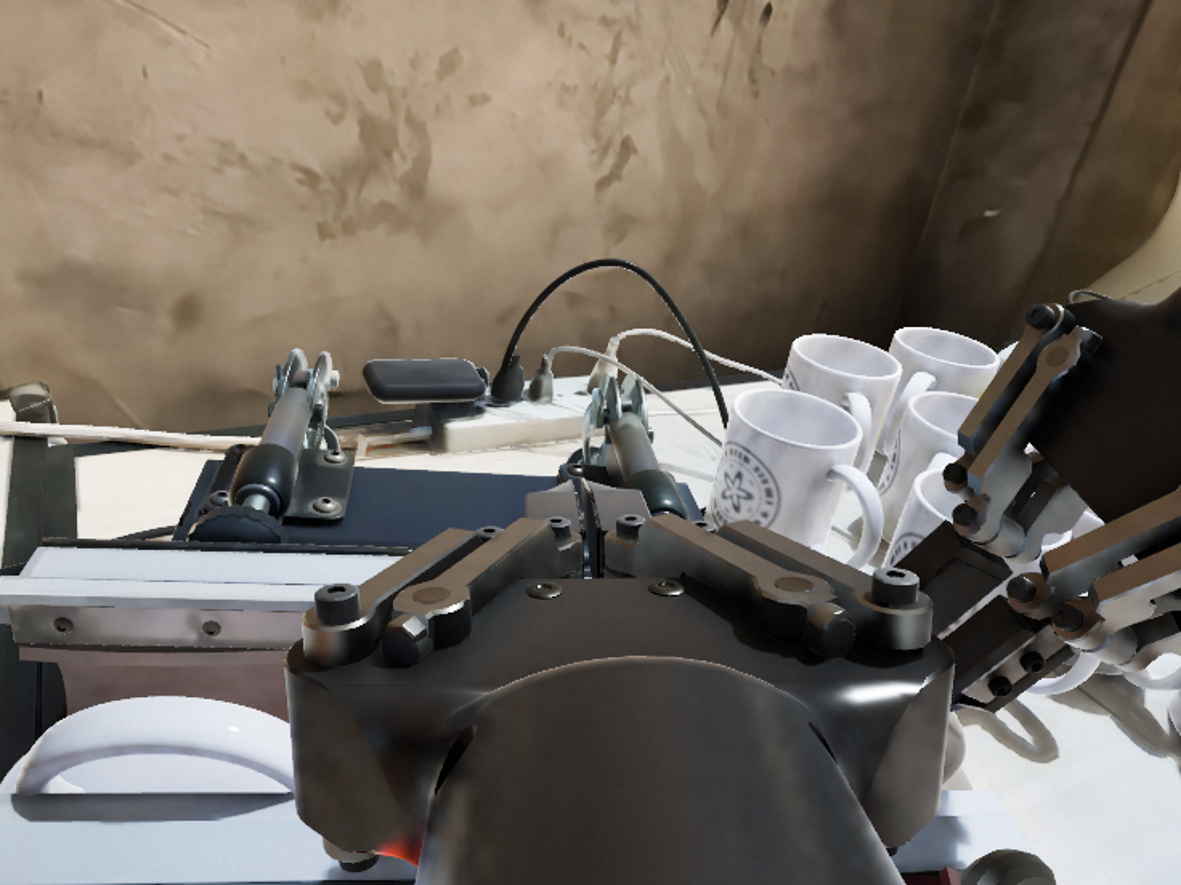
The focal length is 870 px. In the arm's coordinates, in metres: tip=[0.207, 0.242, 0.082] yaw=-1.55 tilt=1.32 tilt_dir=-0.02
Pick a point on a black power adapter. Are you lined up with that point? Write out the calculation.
Black power adapter: pixel (424, 388)
Going straight down, the gripper lands at: (509, 881)
Gap right in the picture ≈ -0.068 m
Gap up in the picture ≈ 0.379 m
Picture right, in the arm's axes = (cos(yaw), sin(yaw)) = (cos(-1.55), sin(-1.55)) = (0.021, -1.000)
Picture up, in the arm's axes = (-sin(yaw), cos(yaw)) = (1.000, 0.021)
Move = gap right × picture right + gap up × picture up = -0.068 × (0.021, -1.000) + 0.379 × (1.000, 0.021) = (0.378, 0.076) m
New position = tip + move = (0.207, 0.242) + (0.378, 0.076) = (0.585, 0.318) m
Distance to move = √(0.378² + 0.076²) = 0.386 m
Lined up (within 0.02 m)? 0.386 ≥ 0.02, so no
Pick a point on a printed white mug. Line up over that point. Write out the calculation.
Printed white mug: pixel (777, 448)
Going straight down, the gripper lands at: (509, 881)
Gap right in the picture ≈ 0.160 m
Gap up in the picture ≈ 0.268 m
Picture right, in the arm's axes = (cos(yaw), sin(yaw)) = (cos(-1.55), sin(-1.55)) = (0.021, -1.000)
Picture up, in the arm's axes = (-sin(yaw), cos(yaw)) = (1.000, 0.021)
Move = gap right × picture right + gap up × picture up = 0.160 × (0.021, -1.000) + 0.268 × (1.000, 0.021) = (0.271, -0.154) m
New position = tip + move = (0.207, 0.242) + (0.271, -0.154) = (0.478, 0.088) m
Distance to move = √(0.271² + (-0.154)²) = 0.312 m
Lined up to begin with (within 0.02 m)? 0.312 ≥ 0.02, so no
